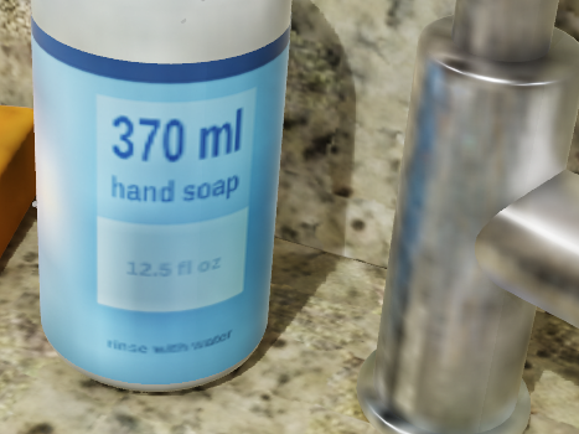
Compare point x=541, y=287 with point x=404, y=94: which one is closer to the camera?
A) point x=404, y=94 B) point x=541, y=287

B

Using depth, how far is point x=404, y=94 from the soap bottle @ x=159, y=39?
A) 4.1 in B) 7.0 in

A

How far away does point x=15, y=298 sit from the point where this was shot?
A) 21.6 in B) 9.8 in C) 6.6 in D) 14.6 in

D

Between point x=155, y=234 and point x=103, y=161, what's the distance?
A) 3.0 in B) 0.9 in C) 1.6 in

B

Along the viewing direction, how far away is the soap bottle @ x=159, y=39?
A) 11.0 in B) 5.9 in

A

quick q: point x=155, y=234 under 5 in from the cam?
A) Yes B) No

B

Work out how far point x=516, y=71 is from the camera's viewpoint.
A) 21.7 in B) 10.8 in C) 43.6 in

B

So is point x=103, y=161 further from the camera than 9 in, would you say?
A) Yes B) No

A

